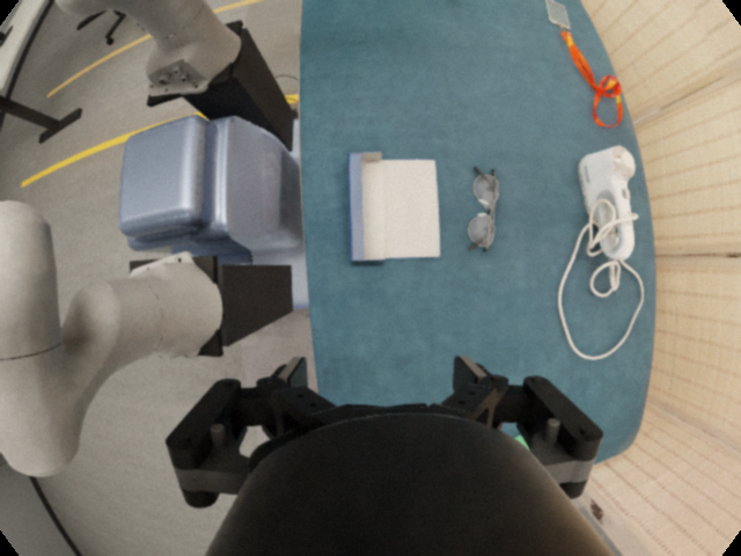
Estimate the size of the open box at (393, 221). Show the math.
Physical size ≈ 15.5 cm
Edges: (392, 160), (395, 258)
Size in pixels = √((395 − 392)² + (258 − 160)²) = 98 px
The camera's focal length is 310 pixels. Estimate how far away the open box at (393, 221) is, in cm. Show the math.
Distance from the camera = focal length × physical size ÷ size in pixels = 310 × 15.5 ÷ 98 = 49.0 cm
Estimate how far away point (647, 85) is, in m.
0.546
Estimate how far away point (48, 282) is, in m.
0.159
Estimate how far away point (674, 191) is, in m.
0.551
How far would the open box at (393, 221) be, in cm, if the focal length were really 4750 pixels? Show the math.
Distance from the camera = focal length × physical size ÷ size in pixels = 4750 × 15.5 ÷ 98 = 751.3 cm
